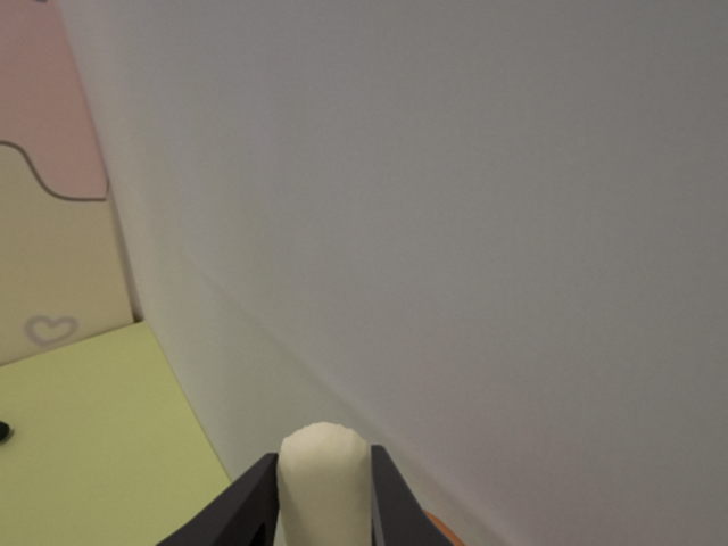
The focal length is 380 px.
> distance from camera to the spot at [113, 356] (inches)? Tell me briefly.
I'd say 20.9 inches.
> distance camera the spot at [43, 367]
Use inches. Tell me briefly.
That's 20.1 inches.
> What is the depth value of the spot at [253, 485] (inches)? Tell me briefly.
The spot at [253, 485] sits about 3.0 inches away.
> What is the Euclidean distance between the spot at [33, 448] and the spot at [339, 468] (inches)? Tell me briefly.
Close to 18.7 inches.
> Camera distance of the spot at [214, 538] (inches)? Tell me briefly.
The spot at [214, 538] sits about 2.3 inches away.
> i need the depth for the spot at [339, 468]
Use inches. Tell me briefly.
Around 3.5 inches.
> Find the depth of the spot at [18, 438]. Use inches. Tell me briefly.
Approximately 15.9 inches.
